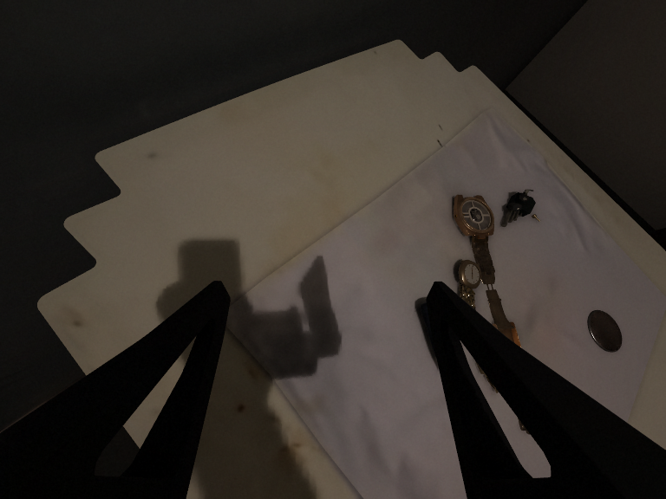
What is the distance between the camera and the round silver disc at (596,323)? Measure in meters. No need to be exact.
approximately 0.30 meters
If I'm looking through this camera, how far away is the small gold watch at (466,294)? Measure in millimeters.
approximately 272 millimeters
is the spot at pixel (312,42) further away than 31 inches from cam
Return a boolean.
false
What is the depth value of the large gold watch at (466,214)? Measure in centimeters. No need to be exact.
approximately 31 centimeters
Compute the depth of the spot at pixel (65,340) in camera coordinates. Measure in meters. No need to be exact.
approximately 0.20 meters
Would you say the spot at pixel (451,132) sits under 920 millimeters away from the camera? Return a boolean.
true
